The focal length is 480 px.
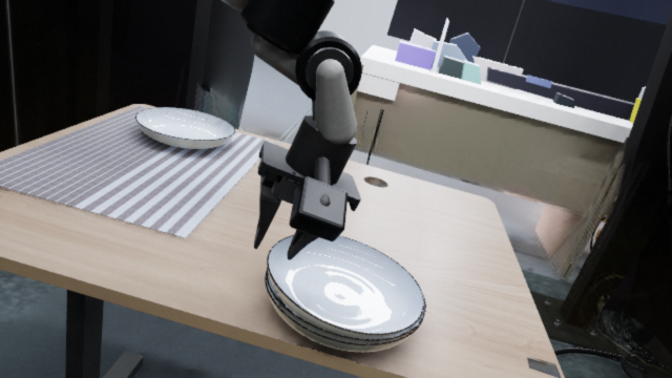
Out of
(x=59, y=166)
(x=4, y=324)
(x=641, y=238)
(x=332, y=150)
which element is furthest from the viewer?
(x=641, y=238)

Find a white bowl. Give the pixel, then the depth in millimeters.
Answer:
(207, 129), 976 millimeters

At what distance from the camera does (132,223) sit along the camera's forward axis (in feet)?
2.02

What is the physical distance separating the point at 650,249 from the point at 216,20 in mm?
2045

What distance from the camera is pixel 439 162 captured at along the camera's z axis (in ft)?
7.24

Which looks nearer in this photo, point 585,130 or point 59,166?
point 59,166

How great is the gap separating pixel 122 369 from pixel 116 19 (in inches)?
55.72

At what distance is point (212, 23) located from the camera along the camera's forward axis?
2.08 m

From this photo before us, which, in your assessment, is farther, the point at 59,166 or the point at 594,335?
the point at 594,335

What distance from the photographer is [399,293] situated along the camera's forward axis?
57.1 centimetres

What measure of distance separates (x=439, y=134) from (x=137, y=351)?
1.49 metres

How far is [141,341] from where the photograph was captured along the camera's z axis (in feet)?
4.34

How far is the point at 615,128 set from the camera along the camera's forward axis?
6.571 feet

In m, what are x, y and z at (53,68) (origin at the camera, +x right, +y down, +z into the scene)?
(-1.128, -0.479, 1.921)

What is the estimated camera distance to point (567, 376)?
1615 millimetres

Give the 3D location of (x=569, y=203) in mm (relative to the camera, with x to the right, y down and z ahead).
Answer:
(1048, 64, 2163)

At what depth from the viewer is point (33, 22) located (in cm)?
176.0

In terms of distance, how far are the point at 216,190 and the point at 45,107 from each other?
62.68 inches
